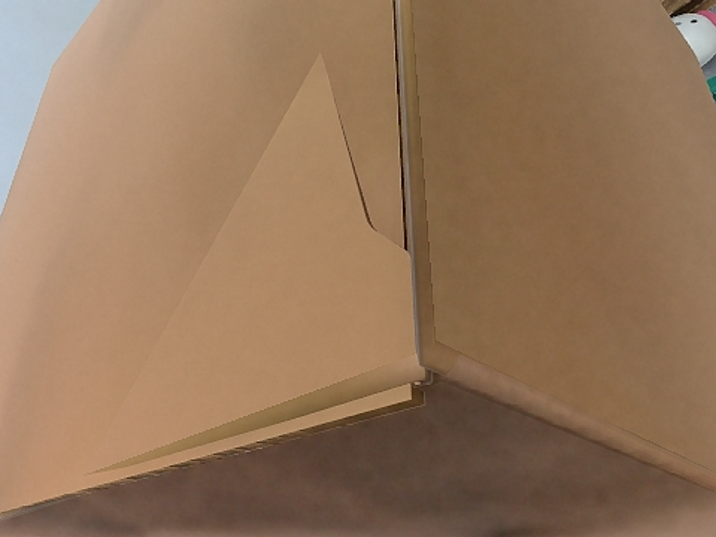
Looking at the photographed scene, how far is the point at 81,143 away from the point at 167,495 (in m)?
0.092

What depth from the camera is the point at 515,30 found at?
0.254 ft

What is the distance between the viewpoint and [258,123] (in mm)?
75

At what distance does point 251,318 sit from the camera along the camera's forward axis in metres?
0.059

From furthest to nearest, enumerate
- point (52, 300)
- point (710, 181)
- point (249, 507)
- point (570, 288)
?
1. point (710, 181)
2. point (52, 300)
3. point (249, 507)
4. point (570, 288)

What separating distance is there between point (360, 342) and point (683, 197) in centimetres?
9.1

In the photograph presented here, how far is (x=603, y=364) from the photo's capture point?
0.059 metres

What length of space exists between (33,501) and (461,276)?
0.070 meters

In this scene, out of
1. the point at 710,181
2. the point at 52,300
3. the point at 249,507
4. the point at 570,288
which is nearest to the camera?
the point at 570,288

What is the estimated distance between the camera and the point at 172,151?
0.305 feet

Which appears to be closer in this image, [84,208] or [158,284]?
[158,284]

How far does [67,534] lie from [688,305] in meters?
0.108

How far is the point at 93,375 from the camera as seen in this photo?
0.271ft

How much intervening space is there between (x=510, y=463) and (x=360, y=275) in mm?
26

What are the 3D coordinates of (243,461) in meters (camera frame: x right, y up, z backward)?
(-0.011, -0.019, -0.061)

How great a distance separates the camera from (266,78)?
0.257 feet

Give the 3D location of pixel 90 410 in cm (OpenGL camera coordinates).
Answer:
(-3.5, -1.9, -7.9)

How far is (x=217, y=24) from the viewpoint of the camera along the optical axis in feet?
0.327

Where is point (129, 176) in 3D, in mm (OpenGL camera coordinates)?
(-39, 16, -103)

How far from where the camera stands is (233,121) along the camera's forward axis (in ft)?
0.265

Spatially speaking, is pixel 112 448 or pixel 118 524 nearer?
pixel 112 448

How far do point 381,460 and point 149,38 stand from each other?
0.106 m
